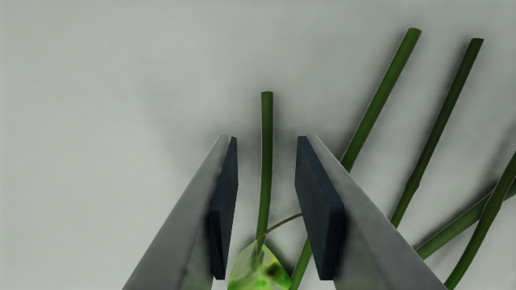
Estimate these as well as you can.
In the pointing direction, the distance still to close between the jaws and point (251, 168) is 1.5 cm.
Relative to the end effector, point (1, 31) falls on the left.
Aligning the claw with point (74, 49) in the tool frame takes 7.6 cm left and 4.0 cm up.
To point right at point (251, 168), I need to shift 0.7 cm left and 1.1 cm down.
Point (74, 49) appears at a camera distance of 9.3 cm.
